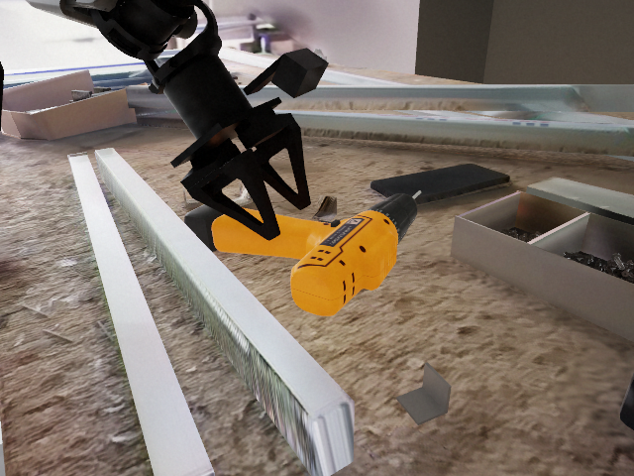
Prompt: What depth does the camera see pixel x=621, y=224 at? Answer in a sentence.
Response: The z-distance from the camera to pixel x=621, y=224 is 399 mm.

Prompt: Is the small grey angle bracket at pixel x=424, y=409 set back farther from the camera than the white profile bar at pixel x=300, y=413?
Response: yes

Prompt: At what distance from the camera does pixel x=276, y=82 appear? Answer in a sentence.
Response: Relative to the camera, pixel x=276, y=82 sits at a depth of 351 mm.

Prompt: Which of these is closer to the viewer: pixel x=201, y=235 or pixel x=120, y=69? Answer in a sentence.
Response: The nearer to the camera, of pixel x=201, y=235 and pixel x=120, y=69, is pixel x=201, y=235.

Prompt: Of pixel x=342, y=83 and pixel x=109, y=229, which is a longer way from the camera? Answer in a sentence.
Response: Of pixel x=342, y=83 and pixel x=109, y=229, the one sitting further away is pixel x=342, y=83.

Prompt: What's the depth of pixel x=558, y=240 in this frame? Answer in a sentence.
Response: The camera's distance to pixel x=558, y=240 comes out to 397 mm.

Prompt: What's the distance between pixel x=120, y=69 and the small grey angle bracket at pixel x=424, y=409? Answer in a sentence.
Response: From pixel x=120, y=69 to the small grey angle bracket at pixel x=424, y=409 it is 1324 mm.

